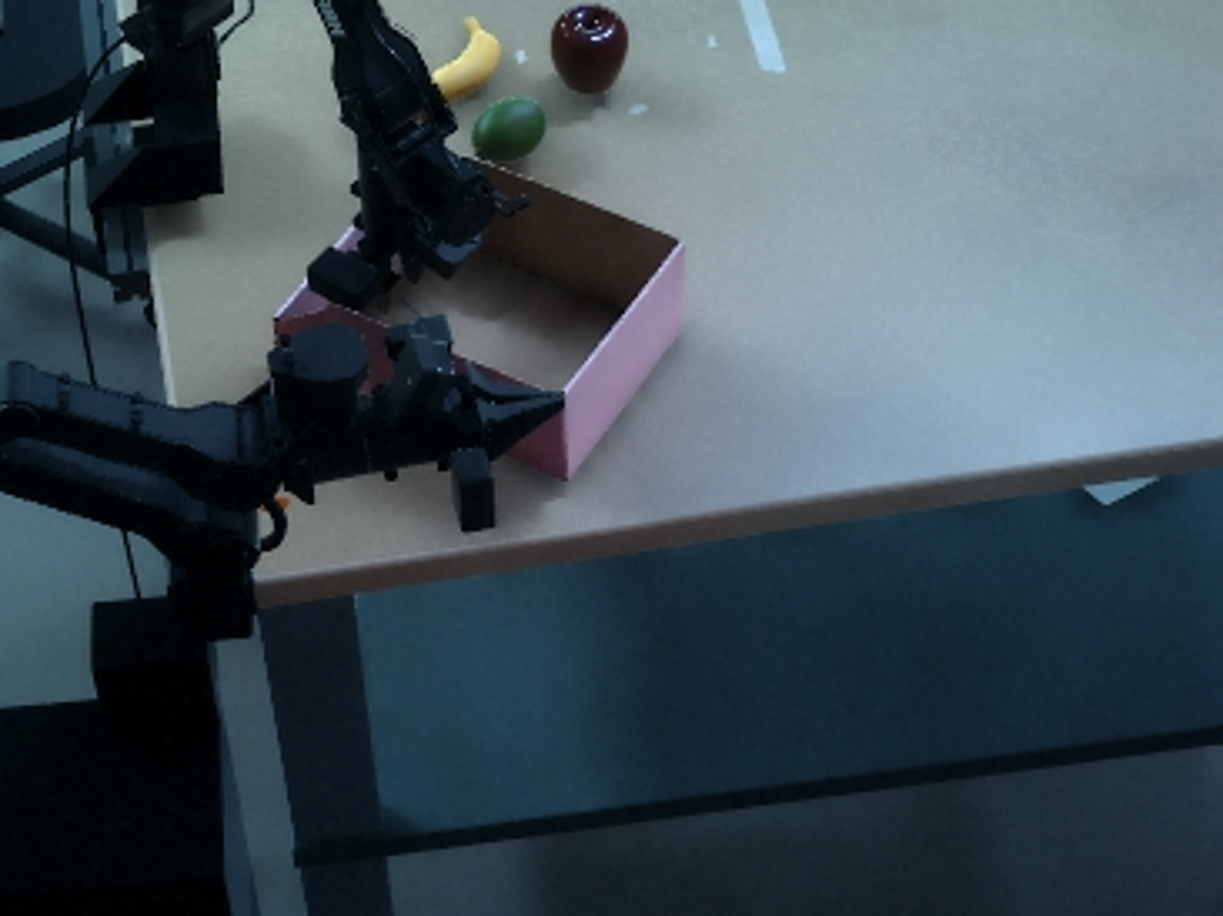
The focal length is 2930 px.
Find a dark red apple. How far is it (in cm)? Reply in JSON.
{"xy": [599, 55], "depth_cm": 279.4}
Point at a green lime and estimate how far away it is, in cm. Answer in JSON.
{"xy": [516, 122], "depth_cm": 276.0}
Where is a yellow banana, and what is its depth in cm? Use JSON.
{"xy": [466, 71], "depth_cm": 284.3}
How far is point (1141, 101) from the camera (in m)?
2.793
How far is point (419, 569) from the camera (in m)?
2.495
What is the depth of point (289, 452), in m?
2.202
